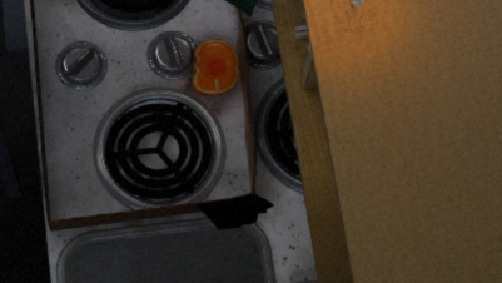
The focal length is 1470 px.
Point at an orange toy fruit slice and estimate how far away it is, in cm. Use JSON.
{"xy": [222, 74], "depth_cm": 152.4}
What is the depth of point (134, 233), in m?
1.469
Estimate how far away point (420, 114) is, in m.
1.083
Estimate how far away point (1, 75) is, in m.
2.203
